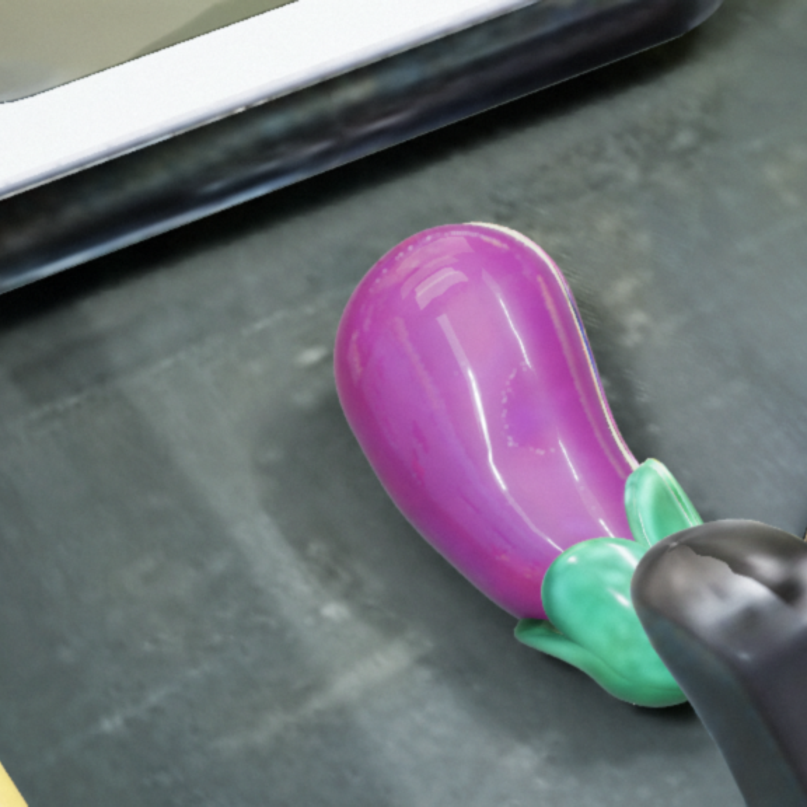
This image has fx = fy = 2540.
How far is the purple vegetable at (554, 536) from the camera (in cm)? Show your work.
True span ≈ 7.1 cm
Opposite edges: (395, 246), (646, 705)
Span in the image = √((646 - 395)² + (705 - 246)²) = 523 px
Distance = focal length × true span / span in the image = 2540 × 7.1 / 523 = 34.5 cm
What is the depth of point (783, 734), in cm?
17.4
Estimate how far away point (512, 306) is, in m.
0.340
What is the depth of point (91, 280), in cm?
39.2
